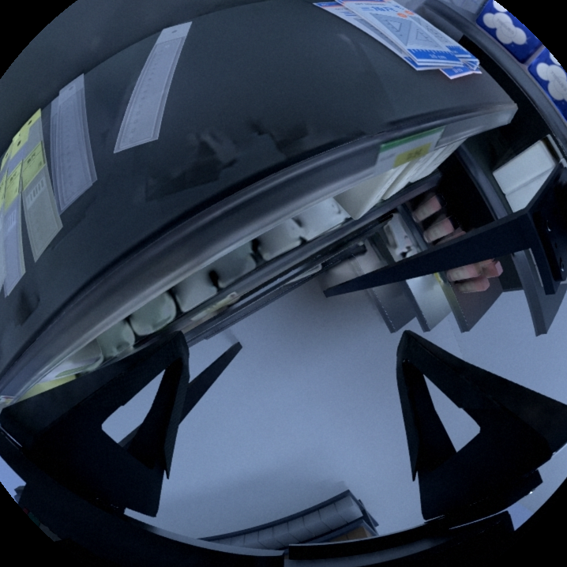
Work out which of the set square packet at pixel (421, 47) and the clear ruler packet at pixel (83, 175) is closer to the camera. the clear ruler packet
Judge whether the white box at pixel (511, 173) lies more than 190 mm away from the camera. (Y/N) Y
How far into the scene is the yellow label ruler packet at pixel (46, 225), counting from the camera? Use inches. 4.7 in
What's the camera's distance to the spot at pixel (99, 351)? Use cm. 33.6 cm
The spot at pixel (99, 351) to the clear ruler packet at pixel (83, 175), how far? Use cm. 34.7 cm
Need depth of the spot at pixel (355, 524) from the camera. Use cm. 86.0 cm
